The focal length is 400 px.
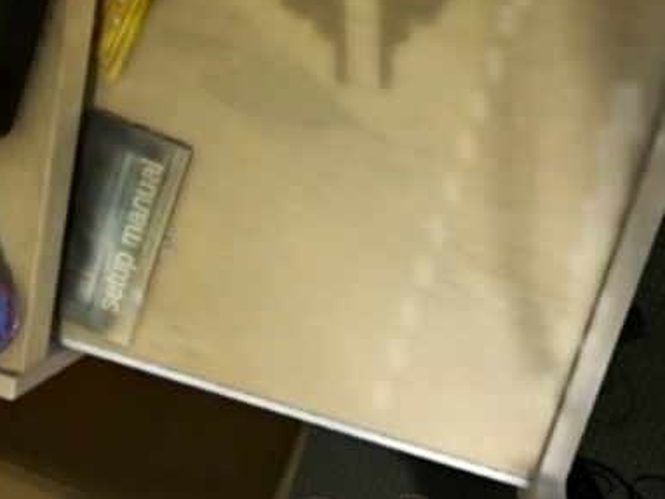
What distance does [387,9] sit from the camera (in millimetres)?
230

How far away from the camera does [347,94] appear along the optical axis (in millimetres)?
249

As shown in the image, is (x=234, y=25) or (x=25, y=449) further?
(x=25, y=449)

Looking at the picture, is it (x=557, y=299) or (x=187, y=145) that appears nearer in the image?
(x=557, y=299)

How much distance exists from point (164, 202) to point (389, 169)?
0.521 ft

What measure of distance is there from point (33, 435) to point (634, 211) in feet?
1.693

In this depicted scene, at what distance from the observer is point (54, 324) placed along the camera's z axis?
13.29 inches

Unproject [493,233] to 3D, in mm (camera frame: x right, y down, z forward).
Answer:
(108, -13, 252)

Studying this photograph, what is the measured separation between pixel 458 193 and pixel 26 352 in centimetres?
31.1

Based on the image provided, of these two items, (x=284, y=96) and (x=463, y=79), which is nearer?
(x=463, y=79)

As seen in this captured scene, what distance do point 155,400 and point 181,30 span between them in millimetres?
384

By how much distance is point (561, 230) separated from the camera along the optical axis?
242 millimetres

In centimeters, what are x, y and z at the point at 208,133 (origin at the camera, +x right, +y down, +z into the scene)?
(-8.3, -8.3, 27.5)

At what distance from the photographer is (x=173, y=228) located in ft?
0.977

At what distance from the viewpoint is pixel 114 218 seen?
0.983 ft

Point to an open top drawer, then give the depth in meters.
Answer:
[479,110], 0.234 meters

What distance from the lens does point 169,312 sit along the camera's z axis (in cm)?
31.5

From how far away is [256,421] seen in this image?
48.4 cm
